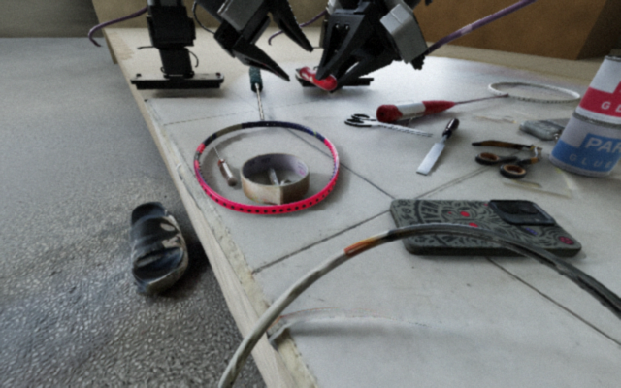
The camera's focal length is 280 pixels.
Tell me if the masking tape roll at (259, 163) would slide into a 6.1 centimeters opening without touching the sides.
no
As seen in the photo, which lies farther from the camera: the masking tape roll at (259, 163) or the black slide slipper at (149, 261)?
the black slide slipper
